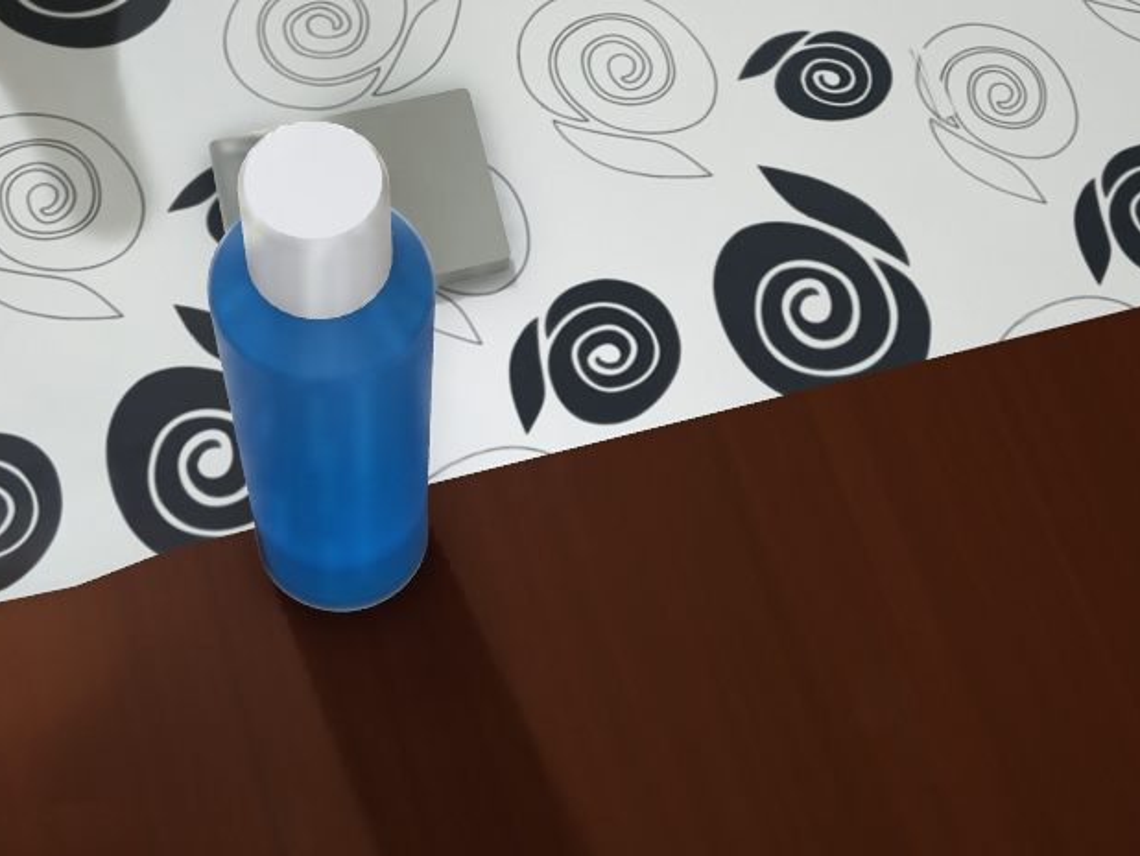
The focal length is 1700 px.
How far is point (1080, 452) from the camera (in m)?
0.550
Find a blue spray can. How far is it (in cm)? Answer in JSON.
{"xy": [353, 489], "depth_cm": 43.1}
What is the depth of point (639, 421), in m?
0.545
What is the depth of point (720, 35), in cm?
60.3
